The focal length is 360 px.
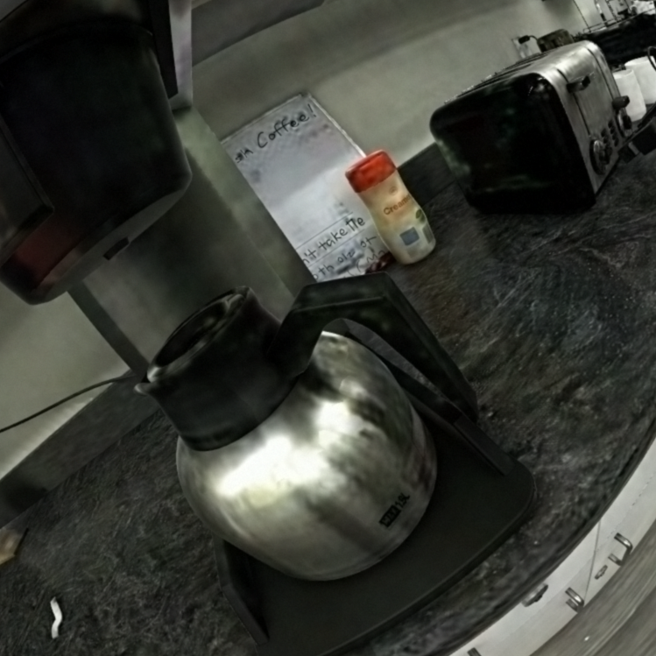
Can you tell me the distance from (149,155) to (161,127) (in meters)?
0.02

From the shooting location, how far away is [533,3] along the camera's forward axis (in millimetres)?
703

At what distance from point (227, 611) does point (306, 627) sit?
0.09 metres

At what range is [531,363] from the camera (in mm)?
268

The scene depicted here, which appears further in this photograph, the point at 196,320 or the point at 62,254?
the point at 196,320

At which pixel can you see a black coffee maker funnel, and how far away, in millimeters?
[64, 196], 103 millimeters

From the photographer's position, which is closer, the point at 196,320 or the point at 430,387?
the point at 196,320

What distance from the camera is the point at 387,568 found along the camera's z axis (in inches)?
7.37

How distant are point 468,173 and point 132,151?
0.50 meters

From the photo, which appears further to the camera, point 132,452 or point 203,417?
point 132,452

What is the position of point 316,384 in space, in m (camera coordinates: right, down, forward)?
(-0.006, 0.030, 0.184)

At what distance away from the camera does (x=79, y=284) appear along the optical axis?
26.5 centimetres

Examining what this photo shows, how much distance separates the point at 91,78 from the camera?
9.4 cm

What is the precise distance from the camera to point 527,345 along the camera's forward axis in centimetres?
28.5

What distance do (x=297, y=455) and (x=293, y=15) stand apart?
784 mm

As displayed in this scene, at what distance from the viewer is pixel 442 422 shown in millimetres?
239

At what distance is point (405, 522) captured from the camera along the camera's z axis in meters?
0.19

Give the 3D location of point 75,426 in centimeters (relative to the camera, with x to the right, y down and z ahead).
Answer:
(-52.0, 22.4, 60.0)

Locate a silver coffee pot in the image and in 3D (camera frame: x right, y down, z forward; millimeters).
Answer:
[250,414], at (-38, 44, 171)
